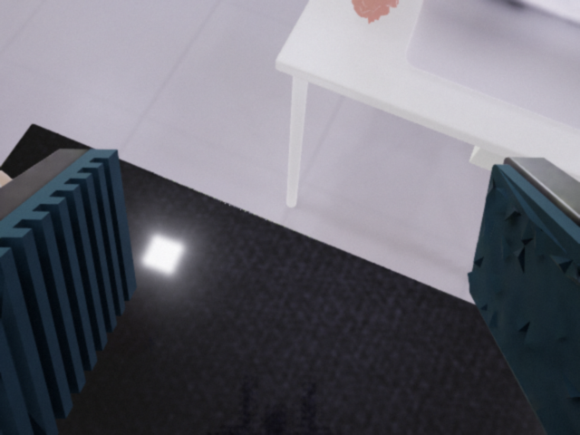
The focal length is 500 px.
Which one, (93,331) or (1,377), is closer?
(1,377)

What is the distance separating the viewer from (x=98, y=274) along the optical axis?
6.9 cm

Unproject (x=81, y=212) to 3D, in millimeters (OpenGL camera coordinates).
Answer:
(-26, 1, -62)

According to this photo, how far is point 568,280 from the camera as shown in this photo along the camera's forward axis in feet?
0.170

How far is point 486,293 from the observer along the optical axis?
74mm

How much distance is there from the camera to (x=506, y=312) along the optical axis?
0.067 m

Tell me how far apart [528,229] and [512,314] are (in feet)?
0.039

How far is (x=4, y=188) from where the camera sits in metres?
0.060

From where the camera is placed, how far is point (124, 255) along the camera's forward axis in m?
0.078

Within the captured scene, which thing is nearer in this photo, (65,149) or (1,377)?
(1,377)

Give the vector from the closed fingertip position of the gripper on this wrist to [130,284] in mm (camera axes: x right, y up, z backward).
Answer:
(-27, -9, -2)

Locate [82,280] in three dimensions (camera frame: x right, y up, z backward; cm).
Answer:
(-2.7, -0.8, -6.5)

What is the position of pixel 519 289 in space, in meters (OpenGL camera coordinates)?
(0.029, -0.009, -0.063)

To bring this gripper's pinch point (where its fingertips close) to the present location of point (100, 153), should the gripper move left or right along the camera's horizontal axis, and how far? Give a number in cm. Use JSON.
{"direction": "left", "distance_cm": 2.9}

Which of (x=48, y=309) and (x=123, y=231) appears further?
(x=123, y=231)

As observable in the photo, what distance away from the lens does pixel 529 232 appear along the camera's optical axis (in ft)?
0.198

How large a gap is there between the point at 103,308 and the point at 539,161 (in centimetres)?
6.6

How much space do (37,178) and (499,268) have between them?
0.205 ft

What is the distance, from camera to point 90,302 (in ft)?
0.218

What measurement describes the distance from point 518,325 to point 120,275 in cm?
5.6

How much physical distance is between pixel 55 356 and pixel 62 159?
2.8 cm

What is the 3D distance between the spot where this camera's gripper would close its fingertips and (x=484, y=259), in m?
0.028

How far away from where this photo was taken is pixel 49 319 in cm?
5.4
